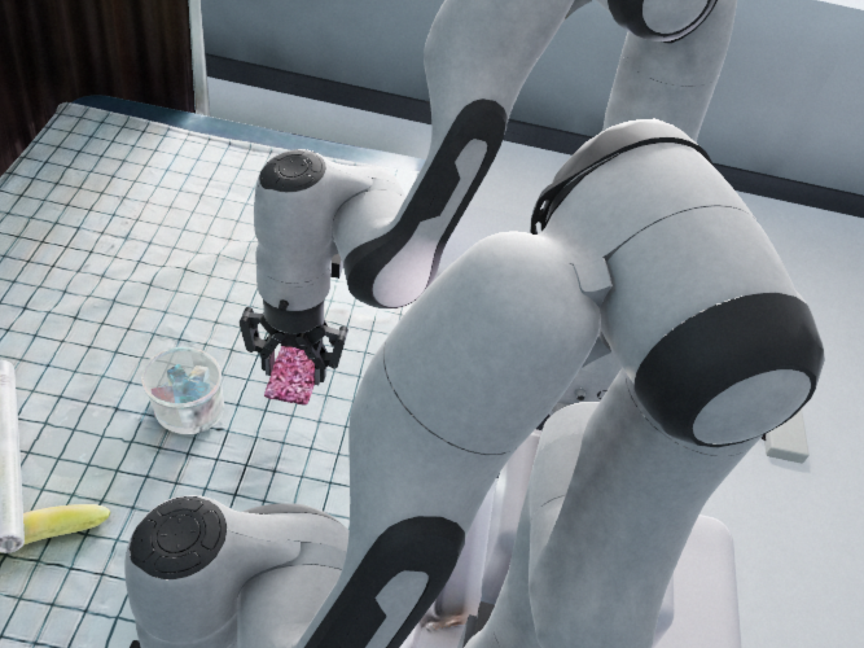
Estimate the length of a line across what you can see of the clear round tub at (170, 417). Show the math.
Physical size ≈ 8.8 cm
Edge pixels: (156, 418), (223, 406)
Apparent size = √((223 − 156)² + (418 − 406)²) = 68 px
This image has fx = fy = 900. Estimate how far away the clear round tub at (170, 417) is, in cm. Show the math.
Depth = focal length × physical size / apparent size = 900 × 8.8 / 68 = 116.5 cm
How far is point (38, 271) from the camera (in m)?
1.38
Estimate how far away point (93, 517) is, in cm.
108.7
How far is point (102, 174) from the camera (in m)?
1.55
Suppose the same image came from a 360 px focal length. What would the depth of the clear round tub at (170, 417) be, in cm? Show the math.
Depth = focal length × physical size / apparent size = 360 × 8.8 / 68 = 46.6 cm
